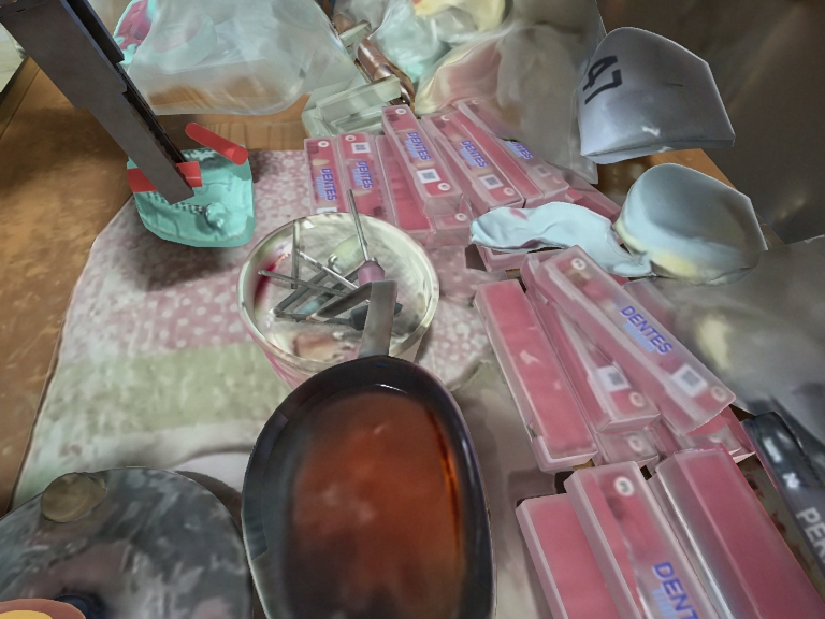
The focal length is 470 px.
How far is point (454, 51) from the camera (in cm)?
34.7
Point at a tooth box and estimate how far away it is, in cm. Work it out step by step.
Position in the image: (679, 401)
Edges: (551, 257), (712, 418)
Size in the image = sqrt((712 - 551)^2 + (418 - 257)^2) = 228 px
True size: about 8.7 cm
Depth = focal length * true size / size in the image = 470 * 8.7 / 228 = 17.9 cm
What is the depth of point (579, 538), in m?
0.17
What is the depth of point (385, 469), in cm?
10.6
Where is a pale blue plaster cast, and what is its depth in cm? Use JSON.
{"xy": [711, 217], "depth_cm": 22.0}
